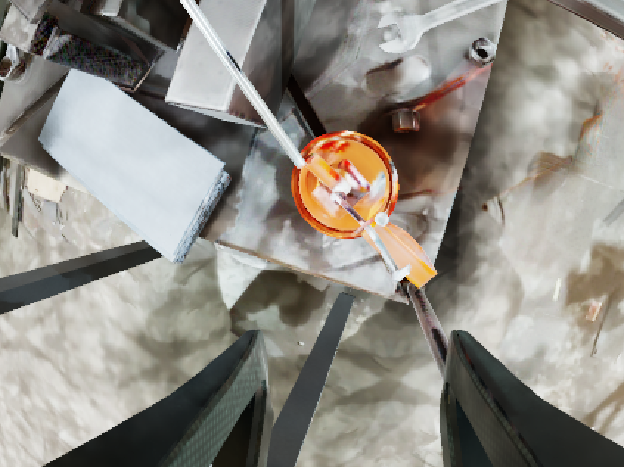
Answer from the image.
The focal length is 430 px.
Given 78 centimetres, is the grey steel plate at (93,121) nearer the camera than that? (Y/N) Y
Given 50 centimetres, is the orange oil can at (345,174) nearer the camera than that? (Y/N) Y
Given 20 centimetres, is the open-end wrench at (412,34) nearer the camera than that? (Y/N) N
